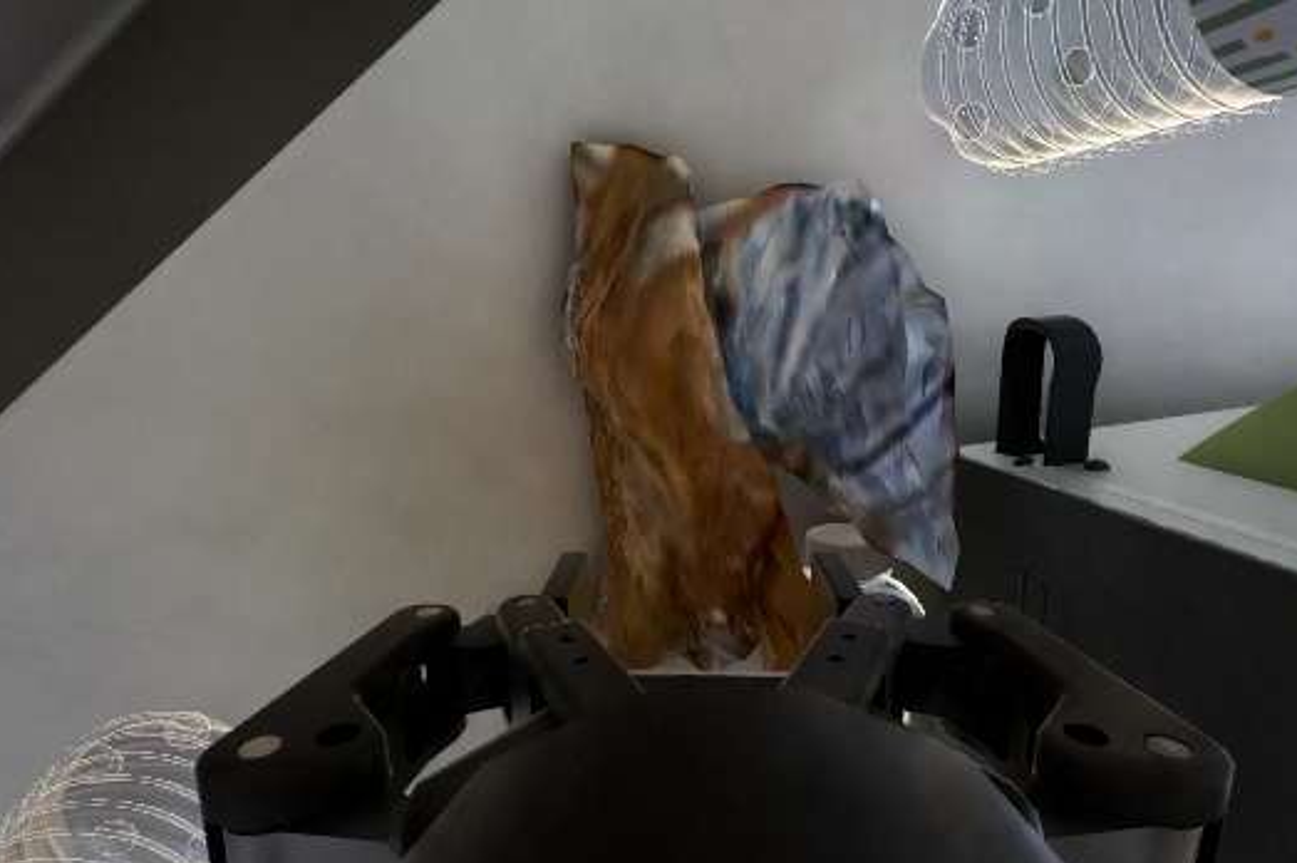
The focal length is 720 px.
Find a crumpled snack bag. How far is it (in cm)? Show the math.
Pixel: (784, 296)
Opposite edges: (758, 194), (758, 644)
Apparent size = 644 - 194 = 450 px
True size ≈ 12.7 cm
Distance from the camera = focal length × true size / apparent size = 720 × 12.7 / 450 = 20.3 cm
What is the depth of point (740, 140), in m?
0.220
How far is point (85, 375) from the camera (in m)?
0.196
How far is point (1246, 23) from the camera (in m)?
0.133
